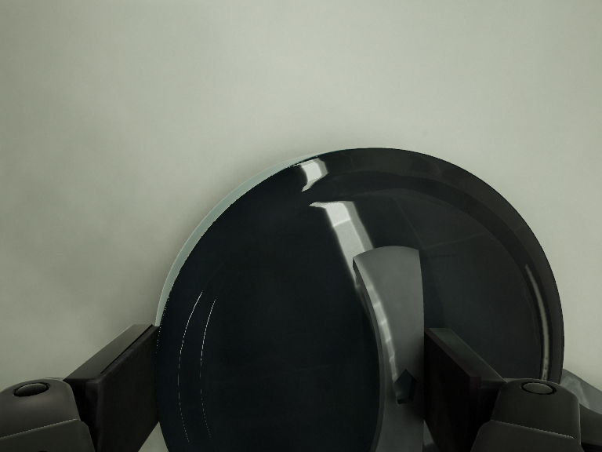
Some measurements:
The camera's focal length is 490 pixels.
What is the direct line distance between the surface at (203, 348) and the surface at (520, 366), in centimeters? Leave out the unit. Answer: 8.4
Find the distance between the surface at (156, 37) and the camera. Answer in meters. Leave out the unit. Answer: 0.150
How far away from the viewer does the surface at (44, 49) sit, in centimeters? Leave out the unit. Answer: 14.4
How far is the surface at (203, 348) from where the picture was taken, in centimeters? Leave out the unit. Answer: 11.4
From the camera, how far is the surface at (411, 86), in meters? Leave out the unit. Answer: 0.167
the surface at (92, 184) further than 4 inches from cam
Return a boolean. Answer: true
